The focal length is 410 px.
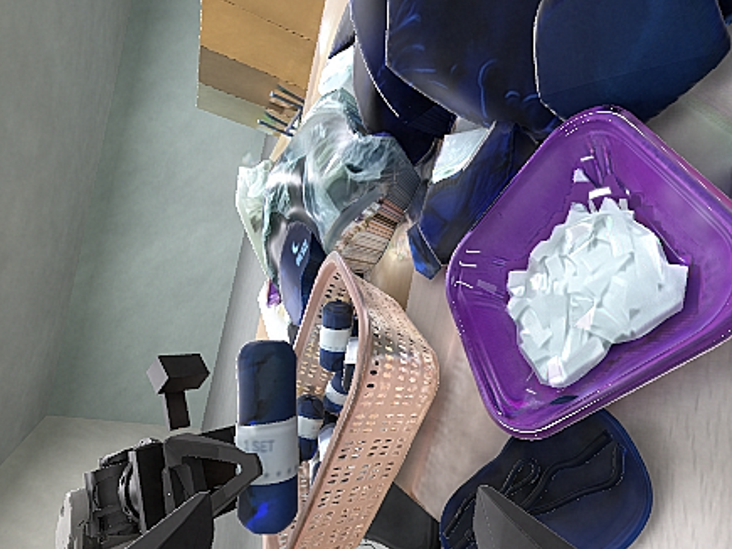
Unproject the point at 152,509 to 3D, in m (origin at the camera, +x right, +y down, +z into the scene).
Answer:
(-0.159, 0.174, 0.275)

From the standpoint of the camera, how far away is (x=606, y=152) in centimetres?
30.1

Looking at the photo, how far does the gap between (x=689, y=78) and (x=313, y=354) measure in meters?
0.507

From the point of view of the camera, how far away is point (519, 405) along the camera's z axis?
0.982 ft

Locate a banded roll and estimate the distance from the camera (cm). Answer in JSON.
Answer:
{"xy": [258, 394], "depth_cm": 26.6}

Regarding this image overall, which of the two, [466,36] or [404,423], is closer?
[466,36]

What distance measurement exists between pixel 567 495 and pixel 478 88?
0.324m

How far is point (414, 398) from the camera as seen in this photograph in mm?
399

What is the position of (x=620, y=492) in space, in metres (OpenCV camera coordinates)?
(0.150, 0.130, 0.241)

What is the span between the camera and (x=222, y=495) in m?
0.261

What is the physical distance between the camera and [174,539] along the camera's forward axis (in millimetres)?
77

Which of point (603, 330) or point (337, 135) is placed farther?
point (337, 135)

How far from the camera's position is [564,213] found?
0.337 meters

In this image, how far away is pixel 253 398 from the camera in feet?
0.874

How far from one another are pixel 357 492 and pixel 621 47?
0.433 meters

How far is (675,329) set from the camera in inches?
9.45

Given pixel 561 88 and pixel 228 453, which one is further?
pixel 561 88

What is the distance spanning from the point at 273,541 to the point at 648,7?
0.620 metres

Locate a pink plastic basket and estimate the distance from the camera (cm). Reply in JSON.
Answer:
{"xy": [397, 383], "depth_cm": 38.4}
